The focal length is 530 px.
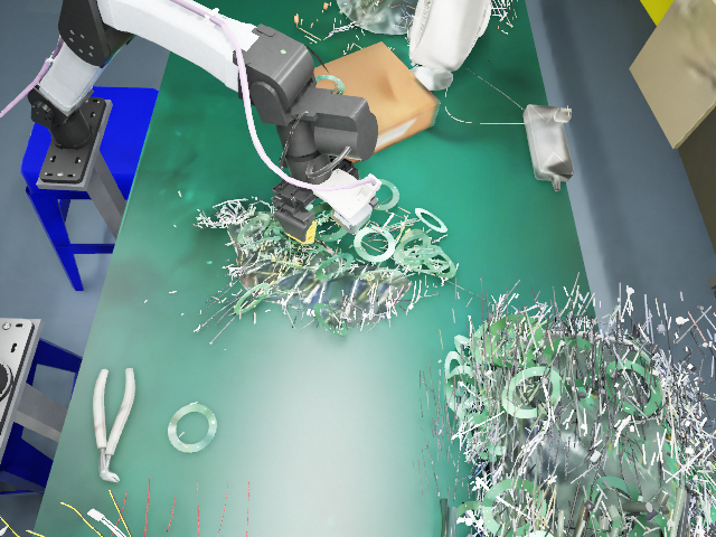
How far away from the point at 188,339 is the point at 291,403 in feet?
0.62

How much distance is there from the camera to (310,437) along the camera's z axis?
2.502 feet

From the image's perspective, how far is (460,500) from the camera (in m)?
0.74

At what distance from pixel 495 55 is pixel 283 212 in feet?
2.43

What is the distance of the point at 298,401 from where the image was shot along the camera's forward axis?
0.79 meters

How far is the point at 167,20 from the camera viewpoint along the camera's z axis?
1.911 feet

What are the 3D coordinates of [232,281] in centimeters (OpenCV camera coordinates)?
(-19.8, 2.0, 83.0)

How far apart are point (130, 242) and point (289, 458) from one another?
44.7 cm

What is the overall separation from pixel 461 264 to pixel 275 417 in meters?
0.41

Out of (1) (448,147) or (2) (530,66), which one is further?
(2) (530,66)

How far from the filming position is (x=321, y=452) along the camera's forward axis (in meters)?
0.75

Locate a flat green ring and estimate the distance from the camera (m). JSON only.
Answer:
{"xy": [391, 238], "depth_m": 0.867}

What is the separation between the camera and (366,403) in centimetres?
79.4

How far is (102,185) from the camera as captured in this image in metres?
1.05

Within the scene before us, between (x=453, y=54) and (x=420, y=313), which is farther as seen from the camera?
(x=453, y=54)

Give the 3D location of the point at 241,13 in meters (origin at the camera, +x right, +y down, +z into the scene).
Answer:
(-0.264, -0.575, 1.191)

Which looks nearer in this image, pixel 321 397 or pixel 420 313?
pixel 321 397

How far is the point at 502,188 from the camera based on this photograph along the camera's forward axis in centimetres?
101.5
